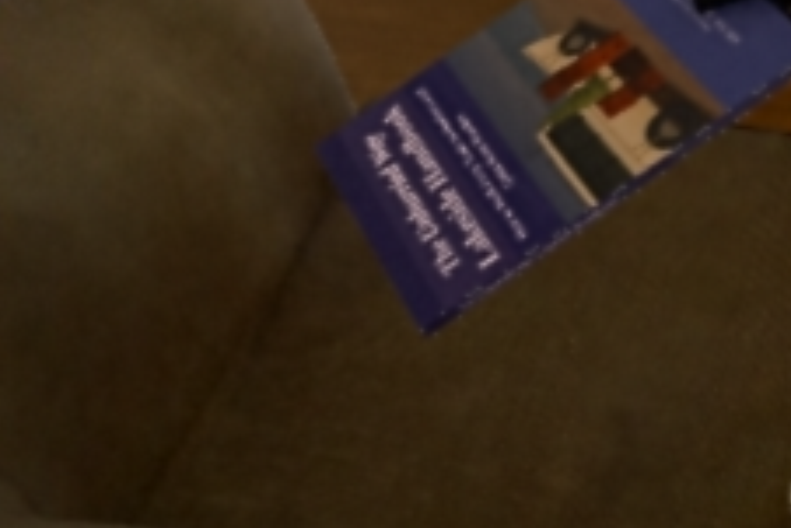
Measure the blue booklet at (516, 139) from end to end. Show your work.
True size ~ 19.8 cm
Opposite edges: (371, 242), (695, 13)
Size in pixels = sqrt((695 - 371)**2 + (242 - 13)**2) = 397 px
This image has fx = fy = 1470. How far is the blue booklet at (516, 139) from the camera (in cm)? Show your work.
Depth = focal length * true size / size in pixels = 1470 * 19.8 / 397 = 73.3 cm
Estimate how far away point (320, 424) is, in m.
1.129
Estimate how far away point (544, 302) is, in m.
1.185
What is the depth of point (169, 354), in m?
1.149
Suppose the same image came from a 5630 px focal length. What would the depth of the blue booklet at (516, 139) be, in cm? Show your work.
Depth = focal length * true size / size in pixels = 5630 * 19.8 / 397 = 280.8 cm
